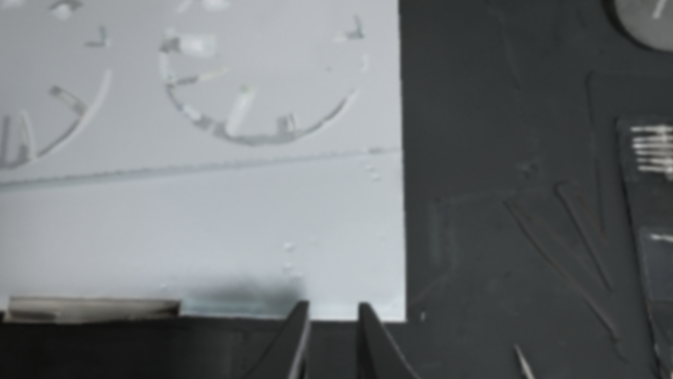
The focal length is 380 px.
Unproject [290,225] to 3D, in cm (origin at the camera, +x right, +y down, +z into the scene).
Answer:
(-1.8, 1.4, 14.6)

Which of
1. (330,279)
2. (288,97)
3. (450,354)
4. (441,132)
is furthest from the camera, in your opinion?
(441,132)

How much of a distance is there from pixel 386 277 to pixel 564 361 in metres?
0.162

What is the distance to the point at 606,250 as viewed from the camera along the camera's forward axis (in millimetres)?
243

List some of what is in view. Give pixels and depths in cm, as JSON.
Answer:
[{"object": "box", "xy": [230, 44], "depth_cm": 17.0}]

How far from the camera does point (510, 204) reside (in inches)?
9.92

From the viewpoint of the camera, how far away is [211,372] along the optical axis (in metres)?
0.223

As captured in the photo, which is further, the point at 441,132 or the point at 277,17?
the point at 441,132

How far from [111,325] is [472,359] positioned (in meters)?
0.219

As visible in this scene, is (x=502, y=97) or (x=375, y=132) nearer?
(x=375, y=132)

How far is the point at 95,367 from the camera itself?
0.224m

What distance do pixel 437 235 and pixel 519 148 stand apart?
0.287ft

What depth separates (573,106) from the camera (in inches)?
10.75

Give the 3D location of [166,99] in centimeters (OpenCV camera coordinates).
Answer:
(-7.2, -3.8, 16.2)

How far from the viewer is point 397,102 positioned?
0.161 m

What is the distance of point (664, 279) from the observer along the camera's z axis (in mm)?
234

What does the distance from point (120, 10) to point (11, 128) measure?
2.70 inches

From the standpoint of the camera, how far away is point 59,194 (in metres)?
0.150
